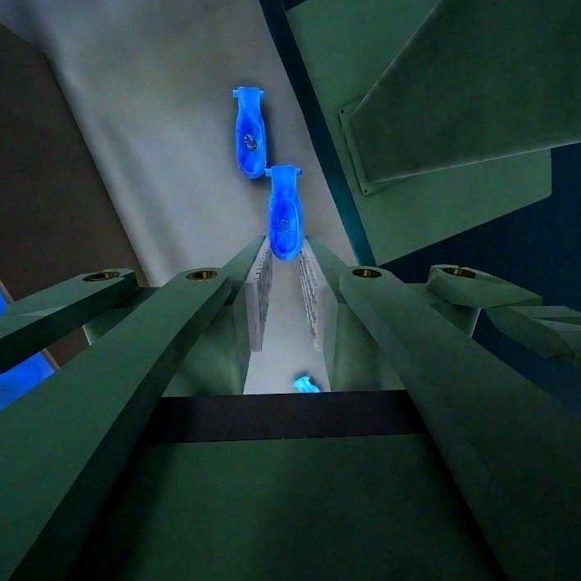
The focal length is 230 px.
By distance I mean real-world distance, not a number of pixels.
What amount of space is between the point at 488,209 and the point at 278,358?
0.657 meters

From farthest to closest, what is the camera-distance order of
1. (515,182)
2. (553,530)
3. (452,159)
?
(515,182) → (452,159) → (553,530)

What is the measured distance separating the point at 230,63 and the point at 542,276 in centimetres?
139.3

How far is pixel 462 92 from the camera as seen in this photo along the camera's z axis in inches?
7.95

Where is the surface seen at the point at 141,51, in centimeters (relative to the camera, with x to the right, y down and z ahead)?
(-7.9, -12.6, 12.1)

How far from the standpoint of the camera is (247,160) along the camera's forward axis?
138 mm

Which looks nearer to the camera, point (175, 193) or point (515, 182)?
point (175, 193)

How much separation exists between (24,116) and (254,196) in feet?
0.347

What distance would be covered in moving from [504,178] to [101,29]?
2.408 ft

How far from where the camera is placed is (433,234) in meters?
0.569

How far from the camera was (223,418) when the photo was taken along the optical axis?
0.92 inches

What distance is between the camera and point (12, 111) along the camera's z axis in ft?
0.323

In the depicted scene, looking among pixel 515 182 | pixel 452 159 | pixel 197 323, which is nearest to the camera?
pixel 197 323

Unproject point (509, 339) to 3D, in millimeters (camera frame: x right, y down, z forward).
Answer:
(1035, 227, 1078)

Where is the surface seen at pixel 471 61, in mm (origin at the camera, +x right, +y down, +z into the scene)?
(149, -189, 183)

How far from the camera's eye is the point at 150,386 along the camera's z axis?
2.3 centimetres

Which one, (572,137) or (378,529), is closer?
(378,529)

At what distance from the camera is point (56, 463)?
0.015 meters

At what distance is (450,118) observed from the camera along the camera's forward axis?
226 mm

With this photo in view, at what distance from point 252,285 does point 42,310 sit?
1.44 inches

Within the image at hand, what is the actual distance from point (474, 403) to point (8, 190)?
0.152 meters

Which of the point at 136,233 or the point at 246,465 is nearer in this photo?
the point at 246,465

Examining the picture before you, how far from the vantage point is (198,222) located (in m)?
0.154
